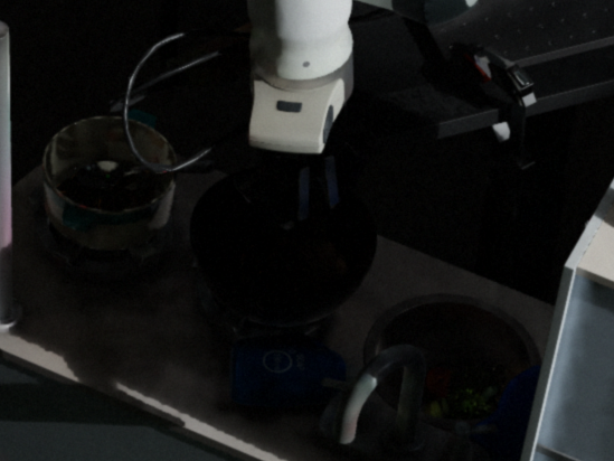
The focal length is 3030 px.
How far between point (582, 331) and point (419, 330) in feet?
1.470

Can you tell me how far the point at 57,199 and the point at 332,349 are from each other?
0.287 m

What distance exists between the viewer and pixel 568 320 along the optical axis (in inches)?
95.04

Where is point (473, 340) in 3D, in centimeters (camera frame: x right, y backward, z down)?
(15.7, -285.4, 10.4)

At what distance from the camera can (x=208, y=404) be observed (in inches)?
107.46

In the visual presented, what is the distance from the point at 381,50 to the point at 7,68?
742 millimetres

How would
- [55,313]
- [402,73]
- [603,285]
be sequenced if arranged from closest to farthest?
[603,285] < [55,313] < [402,73]

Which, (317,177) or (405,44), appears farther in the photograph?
(405,44)

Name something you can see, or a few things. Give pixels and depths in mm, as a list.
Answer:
- blue bottle (300, 372): 2714 mm

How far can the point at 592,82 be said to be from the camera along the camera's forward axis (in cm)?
319.2

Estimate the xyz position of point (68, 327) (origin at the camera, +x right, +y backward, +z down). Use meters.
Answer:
(-0.218, -2.777, 0.088)

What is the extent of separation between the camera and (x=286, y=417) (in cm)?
272.7

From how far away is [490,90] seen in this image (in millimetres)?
3179

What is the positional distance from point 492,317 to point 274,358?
0.771 ft

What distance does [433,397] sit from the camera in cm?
283.0

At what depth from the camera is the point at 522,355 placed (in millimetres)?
2815

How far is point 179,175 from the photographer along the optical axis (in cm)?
292.1
